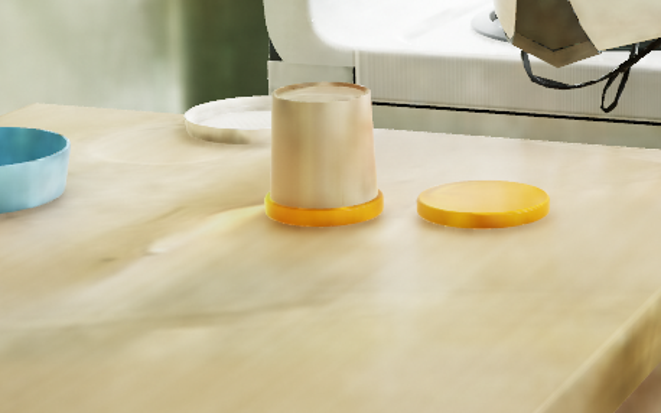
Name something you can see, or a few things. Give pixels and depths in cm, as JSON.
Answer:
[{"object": "small white dish", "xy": [215, 123], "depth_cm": 137.7}, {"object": "small orange lid", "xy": [448, 207], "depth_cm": 113.6}, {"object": "upturned tub", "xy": [326, 166], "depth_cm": 113.2}]

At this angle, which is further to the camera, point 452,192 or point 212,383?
point 452,192

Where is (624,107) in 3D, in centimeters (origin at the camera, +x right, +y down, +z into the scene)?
(21.1, -7.1, 151.4)

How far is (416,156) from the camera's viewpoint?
128.6cm

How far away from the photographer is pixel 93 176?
1.259 meters

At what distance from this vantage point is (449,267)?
3.479 feet

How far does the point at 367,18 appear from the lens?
5.488ft

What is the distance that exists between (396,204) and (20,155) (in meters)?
0.240

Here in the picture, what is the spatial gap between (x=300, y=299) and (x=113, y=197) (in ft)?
0.759

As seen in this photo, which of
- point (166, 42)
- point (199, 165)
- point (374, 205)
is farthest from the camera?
point (166, 42)

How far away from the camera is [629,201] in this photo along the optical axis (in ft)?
3.850

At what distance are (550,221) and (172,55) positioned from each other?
59.7cm

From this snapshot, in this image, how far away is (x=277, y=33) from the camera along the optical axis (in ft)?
5.310

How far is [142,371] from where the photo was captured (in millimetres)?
921

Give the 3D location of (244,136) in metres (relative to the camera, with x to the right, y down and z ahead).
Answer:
(-0.054, -0.044, 1.323)

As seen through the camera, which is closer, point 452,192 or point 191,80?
point 452,192

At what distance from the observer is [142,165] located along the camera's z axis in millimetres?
1284

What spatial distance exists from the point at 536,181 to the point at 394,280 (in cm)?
20.7
